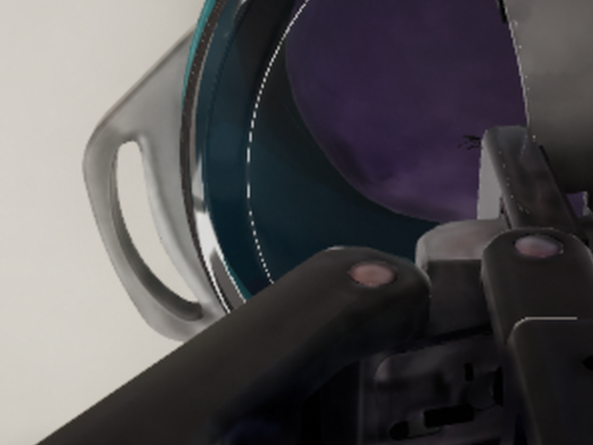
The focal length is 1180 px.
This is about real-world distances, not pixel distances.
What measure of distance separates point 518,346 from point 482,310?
2.2 centimetres

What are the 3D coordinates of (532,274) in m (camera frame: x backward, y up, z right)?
(-0.122, -0.005, 0.024)

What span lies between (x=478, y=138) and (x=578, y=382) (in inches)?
2.91

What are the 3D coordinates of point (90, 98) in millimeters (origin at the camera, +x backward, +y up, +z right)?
(-286, 30, -50)

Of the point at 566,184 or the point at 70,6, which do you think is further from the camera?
the point at 70,6

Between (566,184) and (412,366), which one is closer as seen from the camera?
(412,366)

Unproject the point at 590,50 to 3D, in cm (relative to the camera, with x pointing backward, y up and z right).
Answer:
(-16.0, 2.3, 4.0)

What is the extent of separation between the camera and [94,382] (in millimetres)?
322

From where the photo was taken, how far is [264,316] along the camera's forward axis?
11.5cm

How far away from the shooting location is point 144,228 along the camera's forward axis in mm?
301

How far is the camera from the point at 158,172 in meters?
0.206

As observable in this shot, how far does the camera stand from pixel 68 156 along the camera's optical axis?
0.961 ft

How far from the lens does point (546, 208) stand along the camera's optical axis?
0.466 feet

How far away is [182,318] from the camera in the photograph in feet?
0.715

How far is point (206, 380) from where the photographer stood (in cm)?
10.5

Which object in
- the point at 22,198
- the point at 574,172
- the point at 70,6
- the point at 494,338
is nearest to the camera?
the point at 494,338

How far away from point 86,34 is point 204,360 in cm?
18.5

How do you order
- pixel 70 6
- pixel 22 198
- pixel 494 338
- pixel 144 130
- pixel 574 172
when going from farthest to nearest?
pixel 22 198 → pixel 70 6 → pixel 144 130 → pixel 574 172 → pixel 494 338

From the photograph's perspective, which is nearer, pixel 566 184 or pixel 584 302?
pixel 584 302

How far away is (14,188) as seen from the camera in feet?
0.974

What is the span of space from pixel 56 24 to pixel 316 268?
173 mm

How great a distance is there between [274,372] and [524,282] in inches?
1.16
